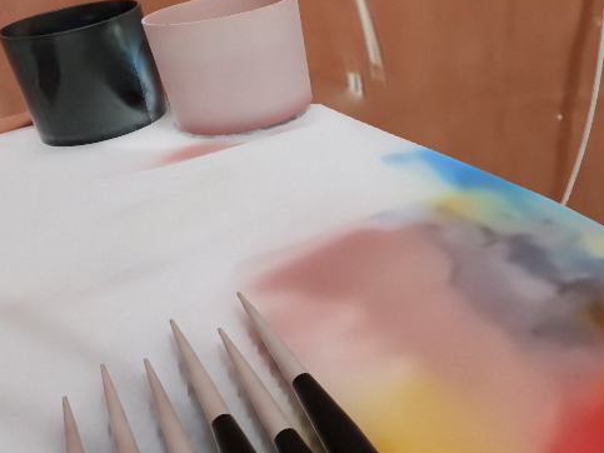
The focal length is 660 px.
Q: From the viewpoint of this shot, is the pale pink cup seen at (245, 50) under 70 cm away? Write 1 for yes and 0 for no.
A: 1
Q: From where this photo was taken, how far away is the black cup seen at (70, 56)? Reply in plain English.
A: Maybe 30.7 cm.
Q: Could you estimate how far the spot at (90, 110) is from the camera? Reply in plain English.
A: That's 31.9 cm.
Q: what depth is the spot at (158, 406) at
Reply in plain English.
A: The spot at (158, 406) sits about 14.0 cm away.
Q: Estimate how far from the lens the spot at (231, 38) is. Reply in plain English.
A: I'd estimate 28.1 cm.
Q: Please estimate how far the pale pink cup seen at (245, 50) lies from the black cup seen at (70, 56). Reply in plain English.
A: Approximately 8.1 cm.
Q: What's the depth to the spot at (230, 117)? Reply in plain English.
A: Close to 29.8 cm.
